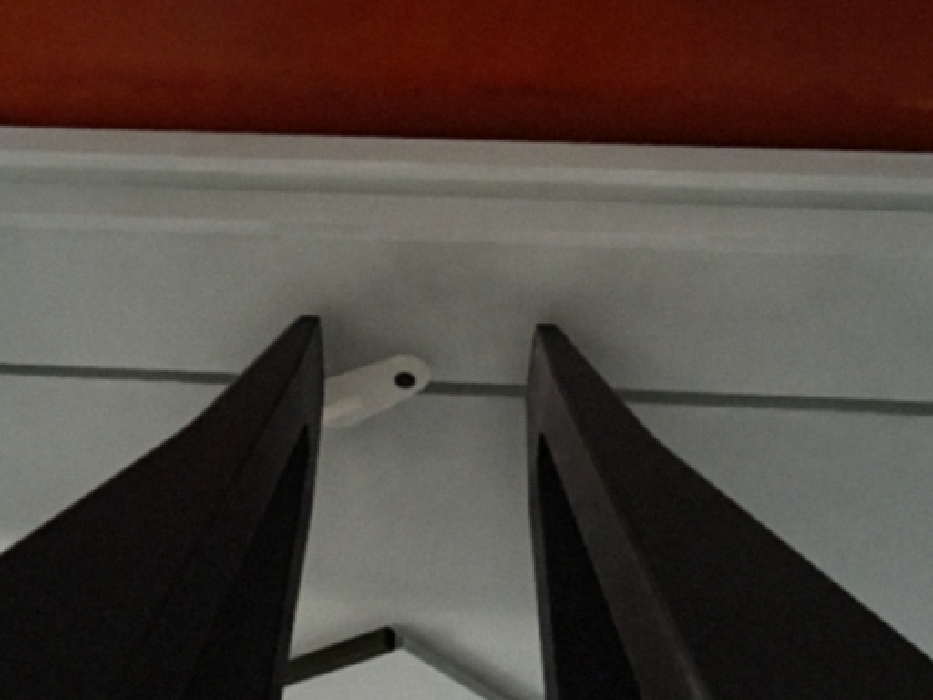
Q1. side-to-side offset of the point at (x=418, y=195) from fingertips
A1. 0.1 cm to the left

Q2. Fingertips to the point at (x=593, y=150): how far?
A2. 3.6 cm

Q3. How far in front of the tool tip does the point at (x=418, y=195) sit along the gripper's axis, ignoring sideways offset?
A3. 0.6 cm

